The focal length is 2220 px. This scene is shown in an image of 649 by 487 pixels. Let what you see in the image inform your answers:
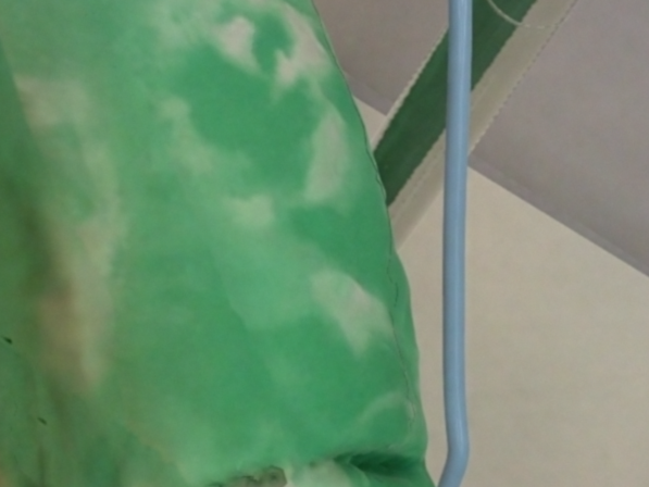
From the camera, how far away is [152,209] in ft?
1.37

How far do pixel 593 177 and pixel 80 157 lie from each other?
39.0cm

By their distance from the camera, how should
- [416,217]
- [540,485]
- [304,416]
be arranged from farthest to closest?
[540,485] > [416,217] > [304,416]

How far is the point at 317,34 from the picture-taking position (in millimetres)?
442

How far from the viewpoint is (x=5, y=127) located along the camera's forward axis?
1.425ft

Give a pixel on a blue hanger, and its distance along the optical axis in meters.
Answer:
(451, 408), 0.370 meters

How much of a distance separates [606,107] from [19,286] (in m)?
0.36

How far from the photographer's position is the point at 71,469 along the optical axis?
16.99 inches

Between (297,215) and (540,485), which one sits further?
(540,485)

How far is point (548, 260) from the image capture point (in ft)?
2.59

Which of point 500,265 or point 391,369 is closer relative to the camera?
point 391,369

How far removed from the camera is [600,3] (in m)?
0.72

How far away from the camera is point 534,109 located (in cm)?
77.2

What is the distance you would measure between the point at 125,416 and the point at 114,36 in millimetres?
72

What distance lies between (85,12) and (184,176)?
0.04 metres

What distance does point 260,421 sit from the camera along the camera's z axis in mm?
409

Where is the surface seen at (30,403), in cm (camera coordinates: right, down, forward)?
(-5.8, 3.2, 44.1)

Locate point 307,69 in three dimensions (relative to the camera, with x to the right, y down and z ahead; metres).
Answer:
(-0.003, -0.034, 0.435)
